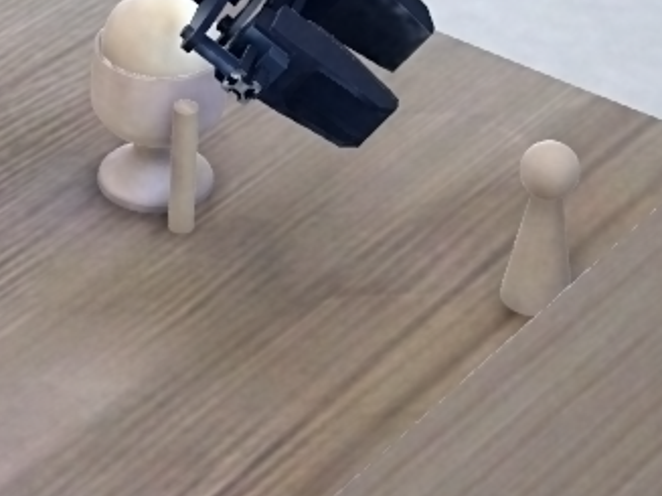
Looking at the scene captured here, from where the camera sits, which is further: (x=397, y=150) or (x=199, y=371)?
(x=397, y=150)

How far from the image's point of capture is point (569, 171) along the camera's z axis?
41.40 inches

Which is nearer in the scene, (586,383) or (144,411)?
(586,383)

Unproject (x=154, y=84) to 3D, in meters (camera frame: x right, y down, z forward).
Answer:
(-0.060, -0.056, 1.083)

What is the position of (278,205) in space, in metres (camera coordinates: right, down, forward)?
(-0.019, -0.015, 1.126)

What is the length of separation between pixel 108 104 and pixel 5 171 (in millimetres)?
60

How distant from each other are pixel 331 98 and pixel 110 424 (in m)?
0.126

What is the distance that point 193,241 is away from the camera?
3.623ft

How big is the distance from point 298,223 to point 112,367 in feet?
0.355

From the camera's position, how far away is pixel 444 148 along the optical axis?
1.164 m

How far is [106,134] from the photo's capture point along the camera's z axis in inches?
45.57

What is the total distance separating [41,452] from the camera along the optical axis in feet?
3.289

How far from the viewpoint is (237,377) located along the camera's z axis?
1.041 metres

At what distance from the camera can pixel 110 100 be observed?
1.093 meters

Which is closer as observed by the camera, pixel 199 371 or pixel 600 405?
pixel 600 405

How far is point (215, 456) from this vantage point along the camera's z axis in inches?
39.63

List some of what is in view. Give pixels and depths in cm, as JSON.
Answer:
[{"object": "wooden pawn", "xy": [539, 282], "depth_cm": 107.4}, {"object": "thin wooden peg", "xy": [179, 162], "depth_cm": 109.0}]

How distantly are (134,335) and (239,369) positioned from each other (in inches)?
1.54
